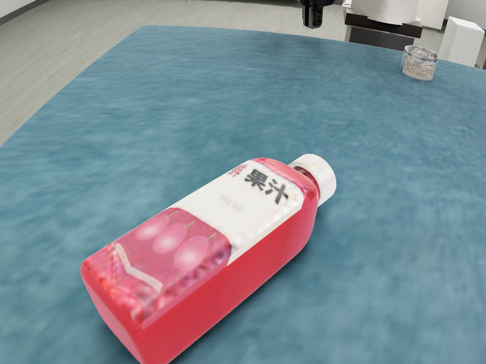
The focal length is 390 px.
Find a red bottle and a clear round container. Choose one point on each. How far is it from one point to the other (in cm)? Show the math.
Red bottle: at (147, 277), depth ≈ 18.5 cm
Clear round container: at (417, 71), depth ≈ 57.1 cm
Offset across the image ≈ 35.6 cm
Depth offset = 57.1 - 18.5 = 38.6 cm
Total distance = √(offset across the image² + depth offset²) = √(35.6² + 38.6²) = 52.5 cm
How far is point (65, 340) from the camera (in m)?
0.21
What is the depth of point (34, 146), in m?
0.36
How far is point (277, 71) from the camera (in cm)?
53.8
